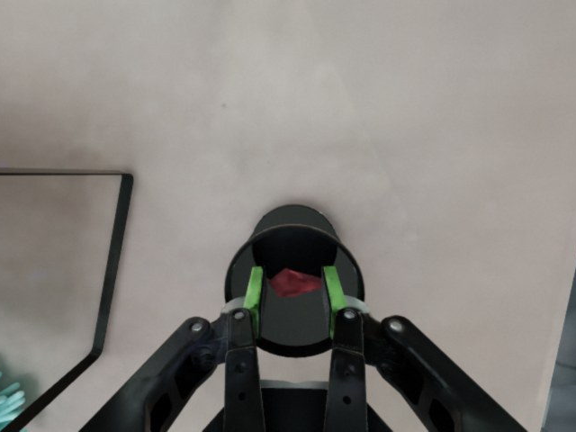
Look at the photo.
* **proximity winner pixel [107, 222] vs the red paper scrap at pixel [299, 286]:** the red paper scrap at pixel [299, 286]
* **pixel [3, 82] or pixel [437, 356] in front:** pixel [437, 356]
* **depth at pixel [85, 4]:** 7.9 inches
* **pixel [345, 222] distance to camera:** 8.9 inches
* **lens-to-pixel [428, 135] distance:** 8.3 inches
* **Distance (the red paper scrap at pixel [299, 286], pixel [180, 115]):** 7.1 inches
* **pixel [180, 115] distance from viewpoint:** 8.4 inches
